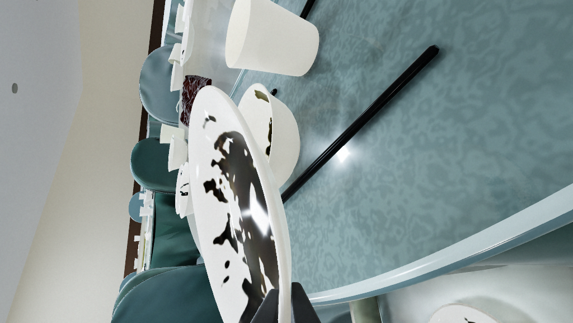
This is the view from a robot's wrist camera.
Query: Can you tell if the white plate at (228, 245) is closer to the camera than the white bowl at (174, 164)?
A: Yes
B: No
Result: A: Yes
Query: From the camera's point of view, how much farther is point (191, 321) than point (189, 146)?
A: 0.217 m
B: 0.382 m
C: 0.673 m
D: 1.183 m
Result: C: 0.673 m
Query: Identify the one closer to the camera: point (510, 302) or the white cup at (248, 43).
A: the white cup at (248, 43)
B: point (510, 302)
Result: A: the white cup at (248, 43)
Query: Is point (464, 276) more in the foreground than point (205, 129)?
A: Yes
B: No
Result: B: No
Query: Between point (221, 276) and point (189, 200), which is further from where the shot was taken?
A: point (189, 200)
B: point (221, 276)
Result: A: point (189, 200)
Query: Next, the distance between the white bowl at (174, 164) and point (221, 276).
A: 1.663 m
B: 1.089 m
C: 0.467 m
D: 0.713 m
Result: D: 0.713 m
